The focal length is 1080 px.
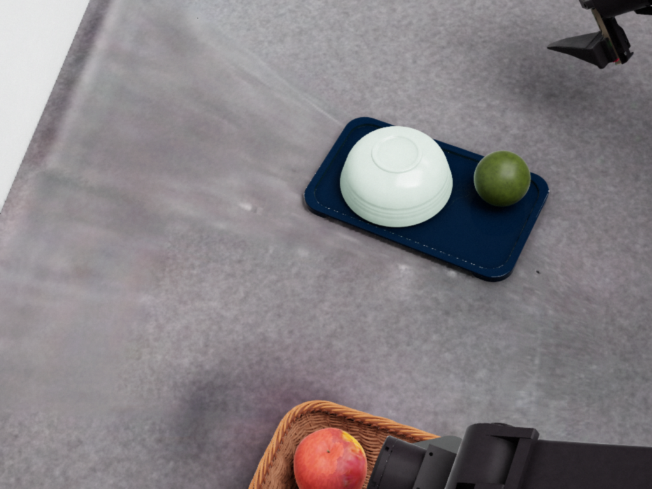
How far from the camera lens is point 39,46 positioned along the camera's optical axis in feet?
4.60

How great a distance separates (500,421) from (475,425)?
379 mm

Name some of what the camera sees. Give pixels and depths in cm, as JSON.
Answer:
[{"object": "pale green bowl", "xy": [388, 186], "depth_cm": 125.7}, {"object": "green fruit", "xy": [502, 183], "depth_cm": 125.0}]

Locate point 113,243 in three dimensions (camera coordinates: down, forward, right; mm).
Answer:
(-1, 1298, -256)

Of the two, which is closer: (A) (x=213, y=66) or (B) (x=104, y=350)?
(B) (x=104, y=350)

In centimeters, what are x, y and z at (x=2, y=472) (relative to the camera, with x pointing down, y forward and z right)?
(24.0, 113.6, -34.0)

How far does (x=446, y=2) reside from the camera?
1.51 meters

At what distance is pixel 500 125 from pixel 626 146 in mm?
159

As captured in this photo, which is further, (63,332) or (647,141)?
(647,141)

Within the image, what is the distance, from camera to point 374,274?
1.26 meters

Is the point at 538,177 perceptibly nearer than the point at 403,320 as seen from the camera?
No

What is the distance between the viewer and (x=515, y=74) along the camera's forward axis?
142.8cm

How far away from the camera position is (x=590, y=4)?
1.21 metres

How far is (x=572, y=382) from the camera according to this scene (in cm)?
116.9

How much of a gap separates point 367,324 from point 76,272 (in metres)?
0.35

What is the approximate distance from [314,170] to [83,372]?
37.8 cm

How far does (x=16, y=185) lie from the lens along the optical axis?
4.445ft

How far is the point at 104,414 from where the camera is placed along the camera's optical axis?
1169 millimetres
